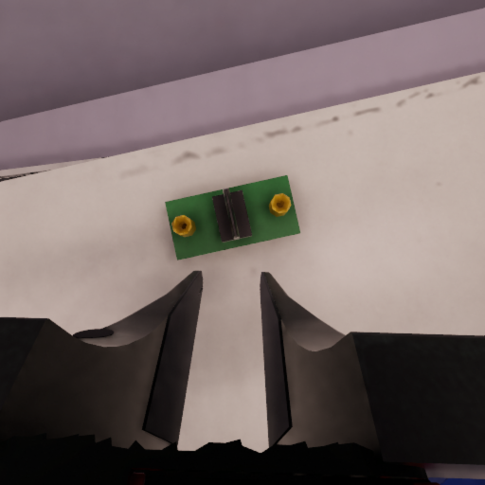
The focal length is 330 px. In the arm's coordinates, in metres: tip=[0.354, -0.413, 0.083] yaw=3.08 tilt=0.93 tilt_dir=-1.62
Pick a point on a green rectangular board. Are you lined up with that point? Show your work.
Green rectangular board: pixel (273, 200)
Spot straight below the gripper: (236, 264)
Error right in the image ≈ 0.022 m
Error up in the image ≈ 0.041 m
Image right, in the arm's axes = (cos(yaw), sin(yaw)) = (cos(3.08), sin(3.08)) = (-0.998, 0.062)
Image up, in the arm's axes = (-sin(yaw), cos(yaw)) = (-0.062, -0.998)
Move = error right × image right + error up × image up = 0.022 × (-0.998, 0.062) + 0.041 × (-0.062, -0.998) = (-0.024, -0.040) m
Goal = tip + move = (0.354, -0.413) + (-0.024, -0.040) = (0.330, -0.453) m
Distance to move = √((-0.024)² + (-0.040)²) = 0.047 m
Lined up (within 0.02 m)? 0.047 ≥ 0.02, so no
